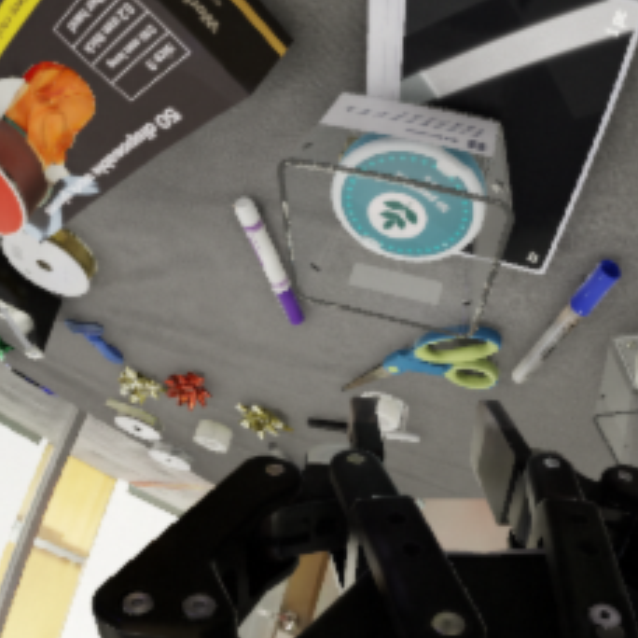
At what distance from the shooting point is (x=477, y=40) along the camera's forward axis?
231mm

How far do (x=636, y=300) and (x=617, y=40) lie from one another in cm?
20.6

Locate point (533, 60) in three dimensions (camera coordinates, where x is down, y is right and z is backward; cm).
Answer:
(-12.3, 9.7, -22.9)

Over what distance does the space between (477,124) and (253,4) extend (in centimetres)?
12.7

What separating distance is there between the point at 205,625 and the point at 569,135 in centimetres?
27.1

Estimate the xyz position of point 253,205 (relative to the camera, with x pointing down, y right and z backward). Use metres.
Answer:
(-0.080, -0.046, -0.386)

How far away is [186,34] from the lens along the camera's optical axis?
0.736ft

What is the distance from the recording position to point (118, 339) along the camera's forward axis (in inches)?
25.47

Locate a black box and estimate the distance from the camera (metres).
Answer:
(146, 60), 0.239 metres

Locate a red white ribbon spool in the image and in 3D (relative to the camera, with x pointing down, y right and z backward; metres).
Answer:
(1, 158), at (-0.101, -0.184, -0.285)

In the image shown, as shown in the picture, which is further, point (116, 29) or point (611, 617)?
point (116, 29)

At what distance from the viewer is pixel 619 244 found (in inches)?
12.57

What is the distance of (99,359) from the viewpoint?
717 millimetres

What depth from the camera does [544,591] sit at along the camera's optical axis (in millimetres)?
82

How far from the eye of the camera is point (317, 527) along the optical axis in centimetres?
11.8

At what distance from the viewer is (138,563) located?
0.084 m

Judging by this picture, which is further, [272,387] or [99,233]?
[272,387]

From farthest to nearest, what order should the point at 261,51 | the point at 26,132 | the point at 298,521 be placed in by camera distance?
the point at 26,132
the point at 261,51
the point at 298,521

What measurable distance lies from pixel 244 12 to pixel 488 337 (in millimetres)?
293

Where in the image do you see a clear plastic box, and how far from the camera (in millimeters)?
(423,149), 235 millimeters
